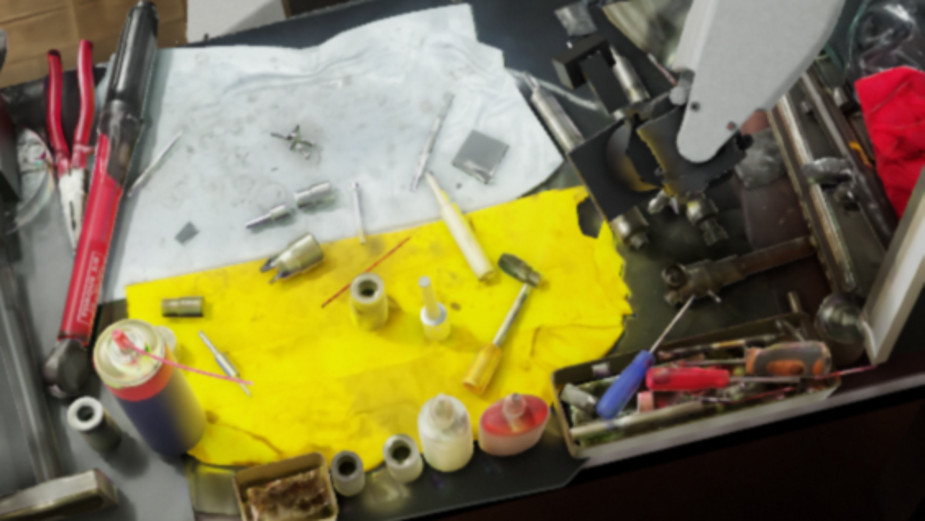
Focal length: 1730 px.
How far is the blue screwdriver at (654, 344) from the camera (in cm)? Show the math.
Physical size ≈ 13.4 cm
Edges: (601, 417), (693, 294)
Apparent size = sqrt((693 - 601)^2 + (417 - 294)^2) = 154 px
Distance from the camera = focal length * physical size / apparent size = 1730 * 13.4 / 154 = 150.5 cm
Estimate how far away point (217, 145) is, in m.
1.601
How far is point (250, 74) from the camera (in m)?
1.628
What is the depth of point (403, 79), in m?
1.613
